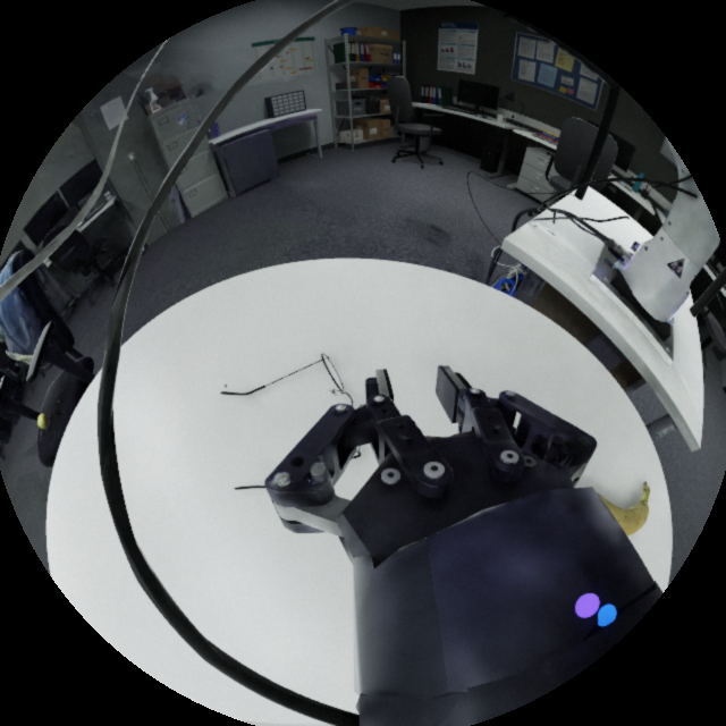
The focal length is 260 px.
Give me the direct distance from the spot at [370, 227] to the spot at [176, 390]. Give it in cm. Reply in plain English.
distance from the spot at [370, 227] to the spot at [176, 390] is roughly 172.5 cm

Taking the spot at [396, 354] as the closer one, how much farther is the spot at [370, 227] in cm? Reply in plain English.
The spot at [370, 227] sits deeper in the scene than the spot at [396, 354], by 135.6 cm.

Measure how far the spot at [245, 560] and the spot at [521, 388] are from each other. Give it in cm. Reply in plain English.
The spot at [521, 388] lies at a distance from the spot at [245, 560] of about 38.3 cm.

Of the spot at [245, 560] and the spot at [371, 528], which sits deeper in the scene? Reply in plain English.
Of the spot at [245, 560] and the spot at [371, 528], the one farther from the camera is the spot at [245, 560].

